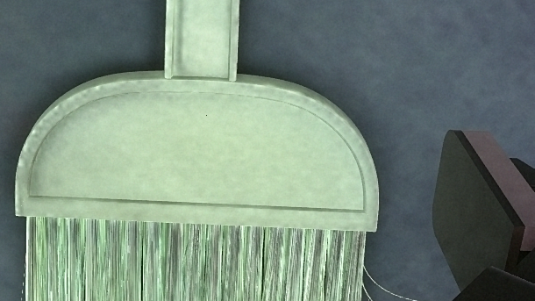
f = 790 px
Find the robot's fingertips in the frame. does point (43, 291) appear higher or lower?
lower
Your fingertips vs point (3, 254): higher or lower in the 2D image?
higher
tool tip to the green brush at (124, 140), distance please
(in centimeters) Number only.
10
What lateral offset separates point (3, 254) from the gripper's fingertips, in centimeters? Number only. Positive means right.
-7
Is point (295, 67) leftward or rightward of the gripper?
right
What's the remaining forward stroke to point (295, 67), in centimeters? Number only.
9
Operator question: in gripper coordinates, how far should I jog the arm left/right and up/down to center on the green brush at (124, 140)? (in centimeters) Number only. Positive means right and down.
-3, 4
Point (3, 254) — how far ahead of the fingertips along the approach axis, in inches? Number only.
4
